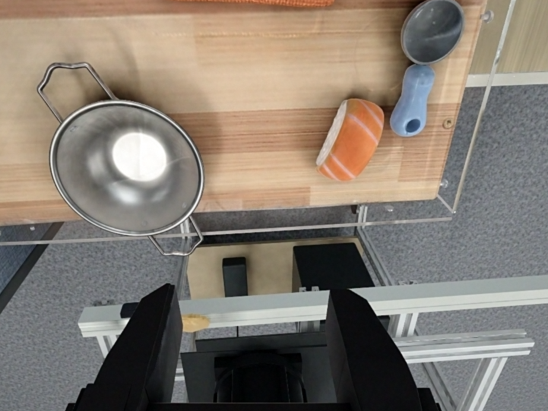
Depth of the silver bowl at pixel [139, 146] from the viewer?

26.2 cm.

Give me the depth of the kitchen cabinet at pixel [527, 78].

38.7 cm.

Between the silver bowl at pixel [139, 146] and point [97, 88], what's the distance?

4.5 cm.

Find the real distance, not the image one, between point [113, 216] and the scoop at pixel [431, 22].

24.5 cm.

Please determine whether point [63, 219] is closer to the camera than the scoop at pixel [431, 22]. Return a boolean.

False

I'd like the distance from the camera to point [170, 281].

109.3 cm.

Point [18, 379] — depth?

124.4 cm.

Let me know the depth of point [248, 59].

24.2 cm.

